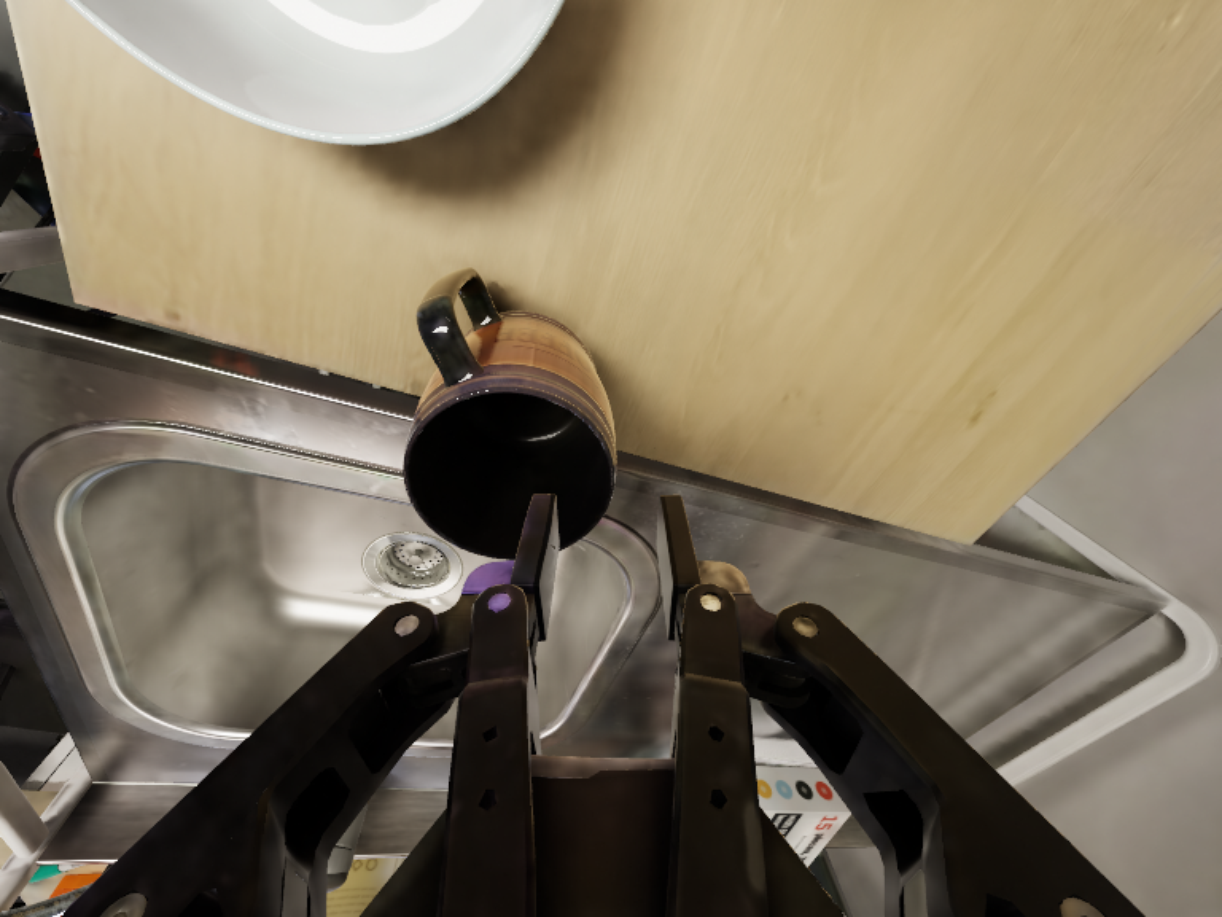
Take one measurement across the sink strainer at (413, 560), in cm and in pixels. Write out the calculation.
Actual size ≈ 6.3 cm
Edges: (413, 541), (413, 587)
Apparent size = 587 - 541 = 46 px
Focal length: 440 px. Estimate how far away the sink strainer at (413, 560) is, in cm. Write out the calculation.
Depth = focal length * actual size / apparent size = 440 * 6.3 / 46 = 60.3 cm
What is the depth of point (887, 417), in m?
0.316
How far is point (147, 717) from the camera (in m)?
0.410
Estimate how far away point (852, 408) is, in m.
0.308
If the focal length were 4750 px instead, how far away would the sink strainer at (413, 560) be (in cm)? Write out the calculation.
Depth = focal length * actual size / apparent size = 4750 * 6.3 / 46 = 650.5 cm
